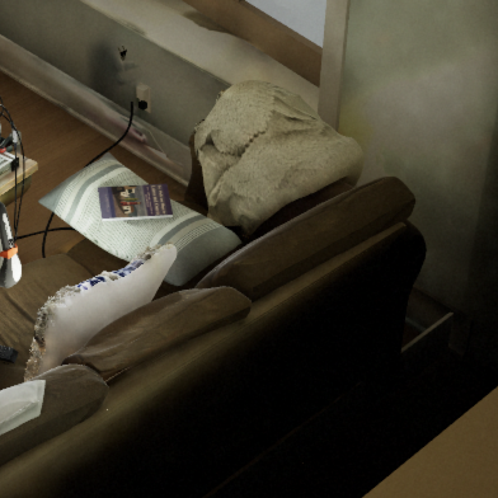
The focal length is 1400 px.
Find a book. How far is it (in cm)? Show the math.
Position in the image: (139, 208)
Edges: (99, 204), (170, 200)
Apparent span = sqrt((170 - 99)^2 + (204 - 200)^2) = 71 px
Physical span ≈ 23.1 cm
Distance = focal length * physical span / apparent span = 1400 * 23.1 / 71 = 455.5 cm
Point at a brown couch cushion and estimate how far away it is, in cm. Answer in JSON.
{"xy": [377, 203], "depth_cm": 417.9}
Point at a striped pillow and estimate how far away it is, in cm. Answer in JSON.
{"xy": [125, 240], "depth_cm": 451.2}
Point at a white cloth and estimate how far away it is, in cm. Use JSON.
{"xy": [4, 405], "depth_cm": 348.0}
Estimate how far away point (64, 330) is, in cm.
389.9
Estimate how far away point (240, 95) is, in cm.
462.1
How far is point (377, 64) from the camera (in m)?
4.658
